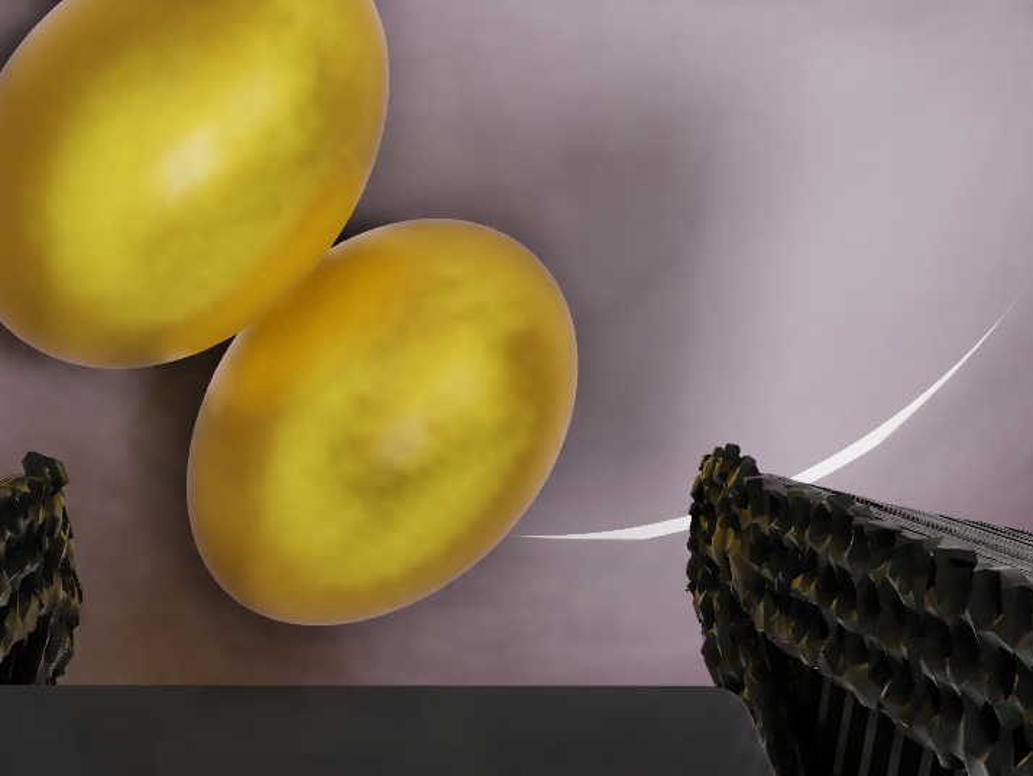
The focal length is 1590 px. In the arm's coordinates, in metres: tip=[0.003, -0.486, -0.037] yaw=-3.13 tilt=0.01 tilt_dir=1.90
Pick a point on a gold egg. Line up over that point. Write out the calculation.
Gold egg: pixel (355, 440)
Spot straight below the gripper: (376, 400)
Error right in the image: about -0.003 m
Error up in the image: about -0.005 m
Image right, in the arm's axes = (cos(yaw), sin(yaw)) = (cos(-3.13), sin(-3.13)) = (-1.000, -0.012)
Image up, in the arm's axes = (-sin(yaw), cos(yaw)) = (0.012, -1.000)
Move = error right * image right + error up * image up = -0.003 * (-1.000, -0.012) + (-0.005) * (0.012, -1.000) = (0.003, 0.005) m
Goal = tip + move = (0.003, -0.486) + (0.003, 0.005) = (0.006, -0.481) m
Distance to move = sqrt(0.003^2 + 0.005^2) = 0.006 m
Lined up before the move (within 0.02 m)? 0.006 < 0.02, so yes
